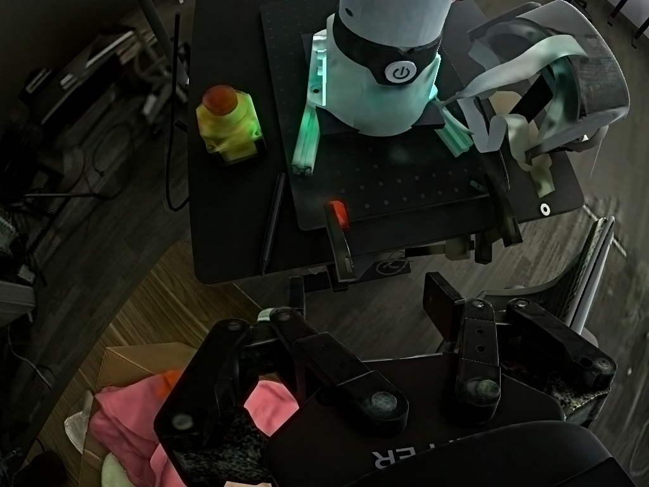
> depth from camera for the pen at (281, 188)
(1) 24.6 cm (2) 14.8 cm (3) 41.0 cm
3
> I'd like the distance from the camera to the surface at (340, 73).
(1) 32.7 cm (2) 65.4 cm (3) 261.6 cm (4) 130.8 cm
1
> Which is nearer in depth, the surface at (528, 113) or the surface at (120, 453)?
(1) the surface at (528, 113) (2) the surface at (120, 453)
2
> I want to know how far the surface at (532, 193) is from the camera.
(1) 66.6 cm (2) 42.2 cm
2
> Measure how far the surface at (340, 73) and the pen at (281, 188) are from each other.
(1) 7.9 cm (2) 16.2 cm (3) 33.2 cm (4) 68.0 cm
2
